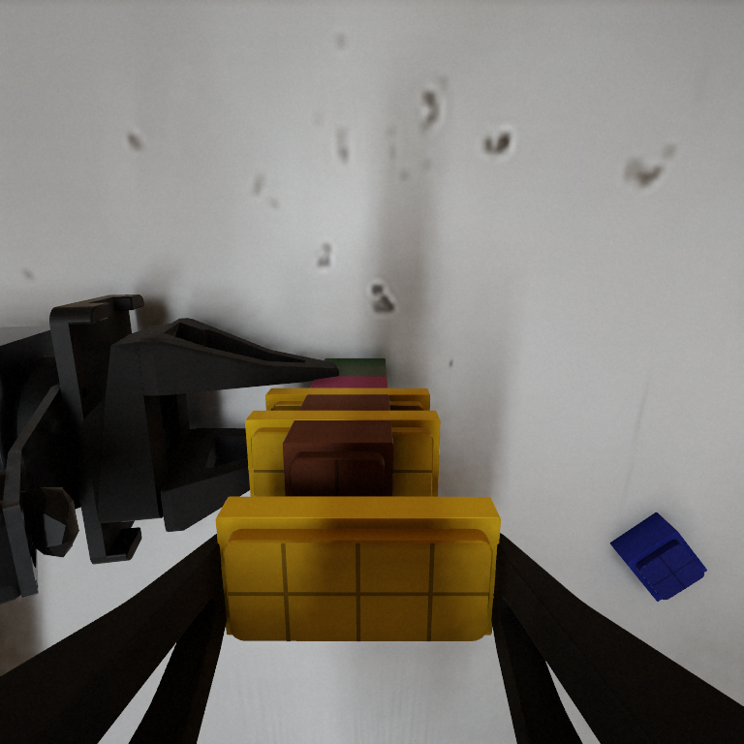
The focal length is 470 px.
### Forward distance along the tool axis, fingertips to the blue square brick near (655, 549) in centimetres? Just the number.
10.4

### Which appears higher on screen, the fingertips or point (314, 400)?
point (314, 400)

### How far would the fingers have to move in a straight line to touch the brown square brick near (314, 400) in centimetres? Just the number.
6.8

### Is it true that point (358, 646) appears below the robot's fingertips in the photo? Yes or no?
yes

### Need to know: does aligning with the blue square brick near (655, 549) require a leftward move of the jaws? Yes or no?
no

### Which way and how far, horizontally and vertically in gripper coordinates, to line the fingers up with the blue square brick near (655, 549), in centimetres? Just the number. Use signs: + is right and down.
(15.5, 9.9)

